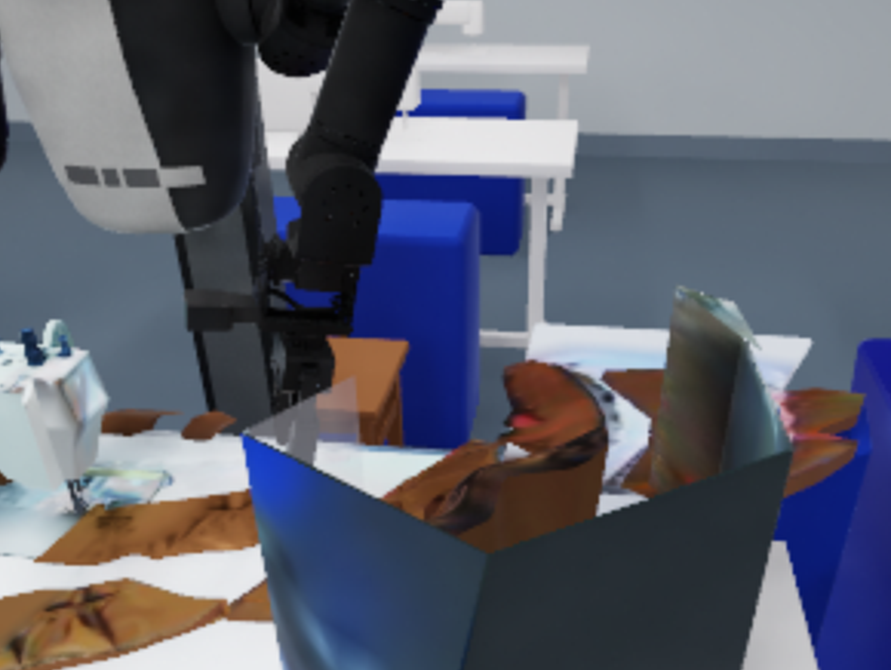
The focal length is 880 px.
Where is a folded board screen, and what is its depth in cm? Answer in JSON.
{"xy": [450, 668], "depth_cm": 61.3}
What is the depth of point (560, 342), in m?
1.35
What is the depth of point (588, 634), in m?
0.65
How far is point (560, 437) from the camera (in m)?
1.11
